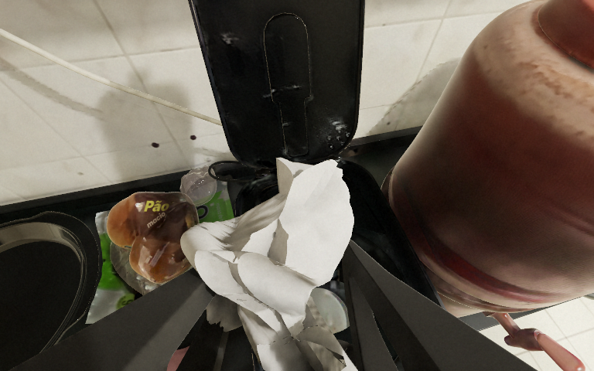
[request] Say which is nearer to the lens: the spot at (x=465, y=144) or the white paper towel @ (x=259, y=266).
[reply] It looks like the white paper towel @ (x=259, y=266) is nearer.
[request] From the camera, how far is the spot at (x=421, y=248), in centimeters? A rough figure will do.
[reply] I'd say 24cm.
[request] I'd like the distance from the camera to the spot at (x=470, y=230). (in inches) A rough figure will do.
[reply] It's 7in away.
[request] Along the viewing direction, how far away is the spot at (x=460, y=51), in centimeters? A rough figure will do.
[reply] About 45cm from the camera.
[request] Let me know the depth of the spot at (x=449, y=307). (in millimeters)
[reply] 287mm from the camera.
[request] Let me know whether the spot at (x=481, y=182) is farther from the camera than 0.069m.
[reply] Yep.
